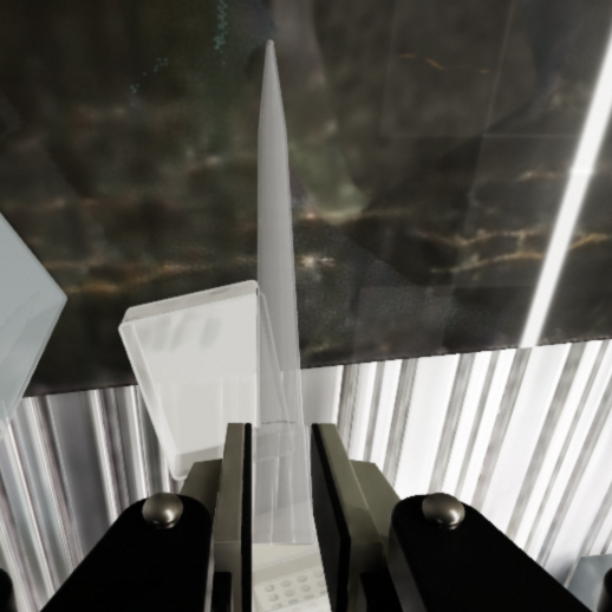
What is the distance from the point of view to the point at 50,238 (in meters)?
0.258

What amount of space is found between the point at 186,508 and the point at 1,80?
0.249 m

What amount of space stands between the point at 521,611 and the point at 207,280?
0.256 meters

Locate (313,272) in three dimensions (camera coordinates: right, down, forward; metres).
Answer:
(0.001, -0.017, 0.299)

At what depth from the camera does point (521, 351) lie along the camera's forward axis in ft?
1.211

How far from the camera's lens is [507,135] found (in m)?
0.295

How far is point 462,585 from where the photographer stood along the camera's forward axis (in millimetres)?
49

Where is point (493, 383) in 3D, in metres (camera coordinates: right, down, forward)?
(0.127, 0.058, 0.362)

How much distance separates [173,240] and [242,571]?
0.229 metres

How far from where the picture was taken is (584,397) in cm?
38.7

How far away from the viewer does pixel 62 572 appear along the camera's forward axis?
13.59 inches

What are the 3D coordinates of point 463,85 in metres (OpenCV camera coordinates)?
(0.077, -0.110, 0.280)

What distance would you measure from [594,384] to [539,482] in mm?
93

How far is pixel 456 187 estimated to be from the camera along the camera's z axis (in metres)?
0.300

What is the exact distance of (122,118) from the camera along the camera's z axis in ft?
0.809

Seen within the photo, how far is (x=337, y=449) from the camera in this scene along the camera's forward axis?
0.092 metres
